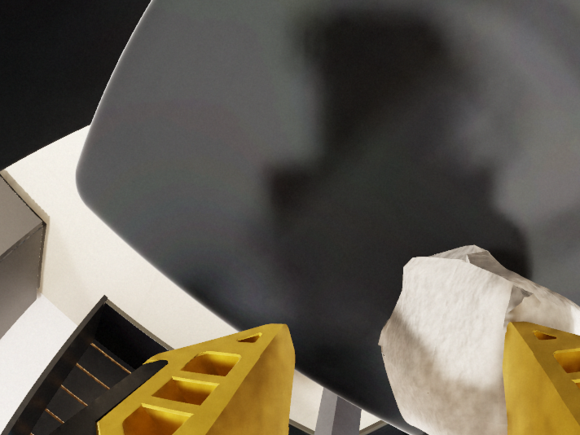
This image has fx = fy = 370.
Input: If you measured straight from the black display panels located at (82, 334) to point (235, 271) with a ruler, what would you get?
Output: 988mm
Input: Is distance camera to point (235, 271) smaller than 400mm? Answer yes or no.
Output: yes
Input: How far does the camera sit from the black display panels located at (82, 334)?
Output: 962mm
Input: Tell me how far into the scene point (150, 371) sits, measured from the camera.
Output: 71mm
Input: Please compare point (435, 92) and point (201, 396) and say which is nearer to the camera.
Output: point (201, 396)
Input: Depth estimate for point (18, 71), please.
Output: 134mm
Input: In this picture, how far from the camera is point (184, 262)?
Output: 239mm
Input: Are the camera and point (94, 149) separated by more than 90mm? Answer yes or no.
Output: yes
